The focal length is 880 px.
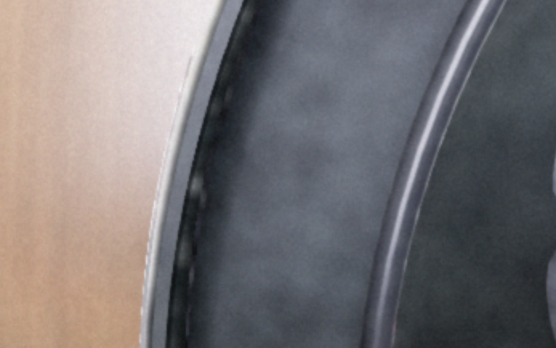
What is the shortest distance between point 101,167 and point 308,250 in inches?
5.89

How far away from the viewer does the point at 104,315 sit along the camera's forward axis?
0.224 metres

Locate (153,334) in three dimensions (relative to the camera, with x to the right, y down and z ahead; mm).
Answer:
(-11, 14, 77)

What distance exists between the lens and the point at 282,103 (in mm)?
77

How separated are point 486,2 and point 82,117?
159mm

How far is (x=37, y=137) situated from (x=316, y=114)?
15.7 cm

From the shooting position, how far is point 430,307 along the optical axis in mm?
162

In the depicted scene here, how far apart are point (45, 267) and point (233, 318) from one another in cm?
15.6

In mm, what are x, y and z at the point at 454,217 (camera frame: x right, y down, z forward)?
(33, 8, 166)

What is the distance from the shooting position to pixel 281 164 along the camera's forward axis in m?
0.077

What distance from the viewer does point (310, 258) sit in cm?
7.8

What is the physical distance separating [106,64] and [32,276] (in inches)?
2.26

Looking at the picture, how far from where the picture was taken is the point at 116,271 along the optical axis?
0.730ft

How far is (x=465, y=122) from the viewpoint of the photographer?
16.1 cm

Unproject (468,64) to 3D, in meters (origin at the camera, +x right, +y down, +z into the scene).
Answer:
(0.016, -0.009, 0.075)

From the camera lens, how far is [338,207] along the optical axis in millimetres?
77

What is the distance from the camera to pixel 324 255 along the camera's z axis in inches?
3.06
